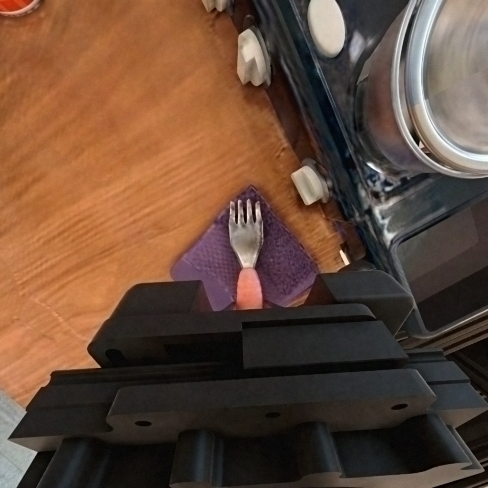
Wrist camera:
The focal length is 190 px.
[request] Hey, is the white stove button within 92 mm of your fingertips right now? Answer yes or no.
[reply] No
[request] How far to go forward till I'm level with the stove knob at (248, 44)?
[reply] 55 mm
